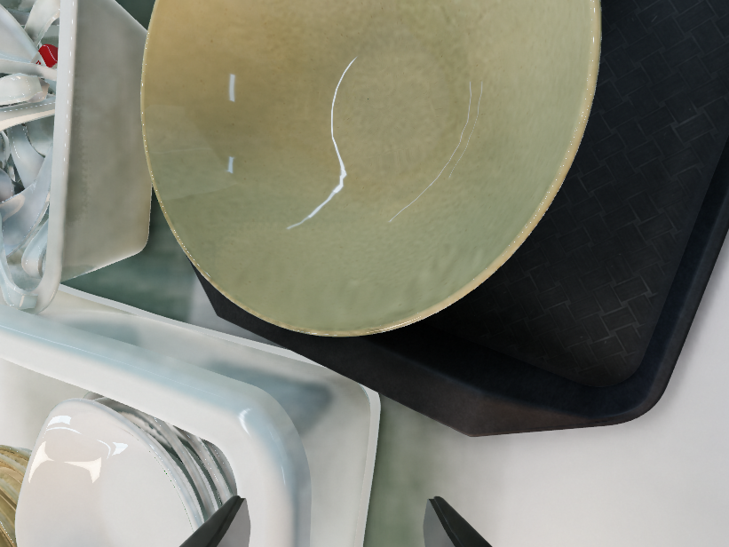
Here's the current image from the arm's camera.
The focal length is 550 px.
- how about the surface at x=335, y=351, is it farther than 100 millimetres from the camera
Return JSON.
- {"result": true}
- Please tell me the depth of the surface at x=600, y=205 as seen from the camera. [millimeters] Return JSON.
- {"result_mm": 265}
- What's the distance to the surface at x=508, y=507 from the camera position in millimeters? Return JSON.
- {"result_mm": 300}
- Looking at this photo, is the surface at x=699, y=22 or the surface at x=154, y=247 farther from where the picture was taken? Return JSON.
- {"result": "surface at x=154, y=247"}
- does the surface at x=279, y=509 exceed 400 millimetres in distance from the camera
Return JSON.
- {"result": false}
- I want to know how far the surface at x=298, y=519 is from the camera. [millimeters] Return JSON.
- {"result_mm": 189}
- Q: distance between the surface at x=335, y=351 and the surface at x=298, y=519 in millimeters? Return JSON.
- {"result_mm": 120}
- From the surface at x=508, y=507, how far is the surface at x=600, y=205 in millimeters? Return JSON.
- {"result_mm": 165}
